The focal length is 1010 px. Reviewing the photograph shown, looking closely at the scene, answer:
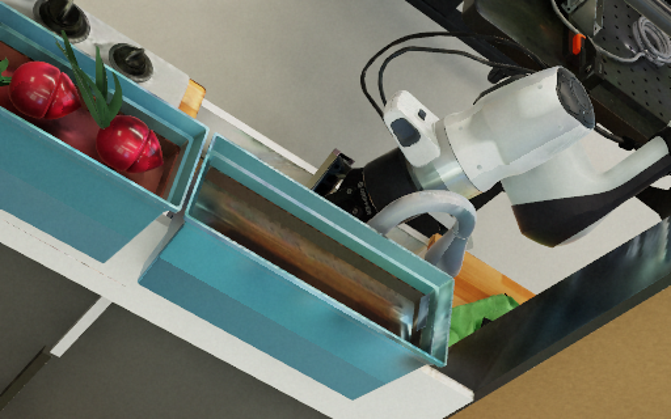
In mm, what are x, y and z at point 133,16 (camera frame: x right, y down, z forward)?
(-393, -375, 1970)

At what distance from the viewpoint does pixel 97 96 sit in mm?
770

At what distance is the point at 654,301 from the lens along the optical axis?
87.7cm

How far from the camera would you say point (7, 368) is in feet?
3.530

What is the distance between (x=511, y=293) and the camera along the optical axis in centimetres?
125.3

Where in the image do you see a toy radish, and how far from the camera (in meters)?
[138, 151], 0.797 meters

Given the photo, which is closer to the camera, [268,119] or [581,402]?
[581,402]

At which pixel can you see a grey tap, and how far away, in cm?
(450, 242), 96.0 cm

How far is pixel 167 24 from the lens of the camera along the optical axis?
79.36 inches

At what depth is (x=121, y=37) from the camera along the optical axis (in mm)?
1068

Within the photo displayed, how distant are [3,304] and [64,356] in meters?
0.089

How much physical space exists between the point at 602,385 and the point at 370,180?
0.307 metres

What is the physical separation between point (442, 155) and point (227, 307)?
11.08 inches

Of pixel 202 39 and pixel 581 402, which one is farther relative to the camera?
pixel 202 39

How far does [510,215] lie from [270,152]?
1300 mm

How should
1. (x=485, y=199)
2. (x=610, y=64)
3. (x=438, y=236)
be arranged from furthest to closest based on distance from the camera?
(x=485, y=199) > (x=610, y=64) > (x=438, y=236)

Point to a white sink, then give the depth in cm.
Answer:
[88, 313], 96.9 cm

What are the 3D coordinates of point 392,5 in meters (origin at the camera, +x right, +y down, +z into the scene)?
(0.143, -0.510, 2.541)

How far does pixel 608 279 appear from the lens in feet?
2.885

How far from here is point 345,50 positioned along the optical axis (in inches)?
91.46

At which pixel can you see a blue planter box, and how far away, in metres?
[338,363], 0.900 metres

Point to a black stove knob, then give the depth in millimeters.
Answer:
(143, 76), 1051 millimeters
